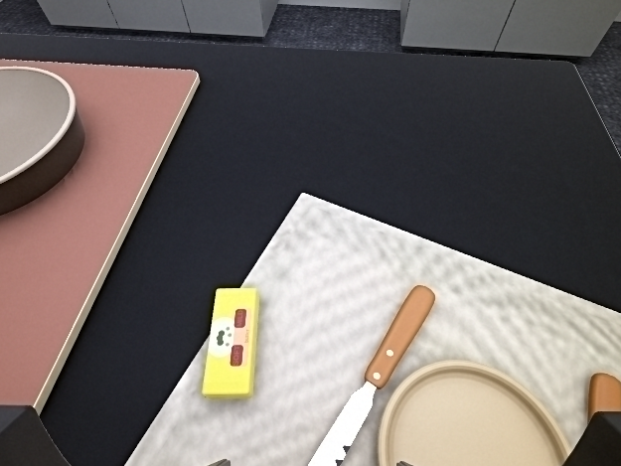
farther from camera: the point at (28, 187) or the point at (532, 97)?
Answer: the point at (532, 97)
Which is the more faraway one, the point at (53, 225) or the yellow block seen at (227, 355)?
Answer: the point at (53, 225)
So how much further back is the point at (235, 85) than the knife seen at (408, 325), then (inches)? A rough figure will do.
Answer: approx. 8 inches
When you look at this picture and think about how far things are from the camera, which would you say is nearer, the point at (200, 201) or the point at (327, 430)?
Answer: the point at (327, 430)
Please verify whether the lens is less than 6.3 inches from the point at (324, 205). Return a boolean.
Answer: false
